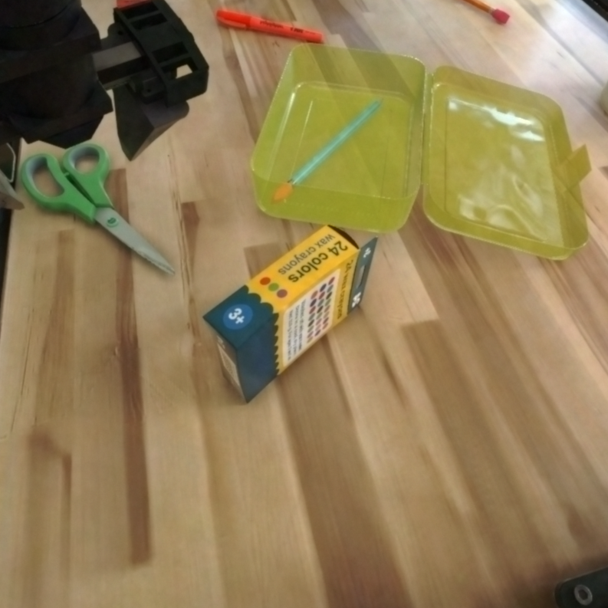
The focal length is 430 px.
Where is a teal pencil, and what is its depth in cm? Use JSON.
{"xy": [330, 146], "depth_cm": 40.5}
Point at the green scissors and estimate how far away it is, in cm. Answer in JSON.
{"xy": [110, 221], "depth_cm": 34.9}
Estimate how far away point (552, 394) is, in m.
0.297
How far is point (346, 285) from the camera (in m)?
0.285
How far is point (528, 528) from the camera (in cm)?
25.3
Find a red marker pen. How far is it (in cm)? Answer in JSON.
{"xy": [254, 22], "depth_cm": 51.9}
